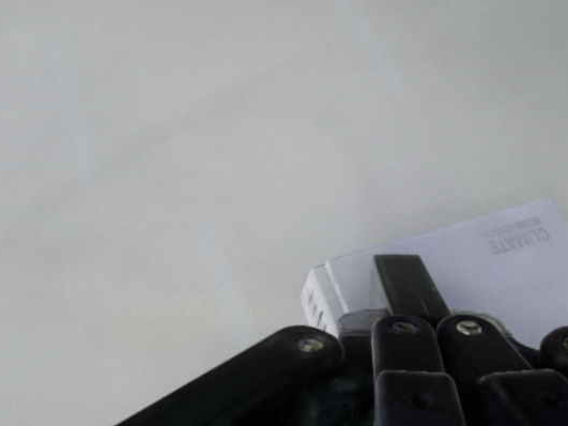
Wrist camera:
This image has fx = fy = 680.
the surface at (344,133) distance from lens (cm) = 25.3
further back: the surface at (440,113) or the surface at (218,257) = surface at (440,113)
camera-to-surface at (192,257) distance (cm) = 22.4
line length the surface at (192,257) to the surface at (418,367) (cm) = 12.2
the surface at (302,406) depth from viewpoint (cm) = 12.1
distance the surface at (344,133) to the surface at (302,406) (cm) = 14.9
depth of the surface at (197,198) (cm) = 23.6
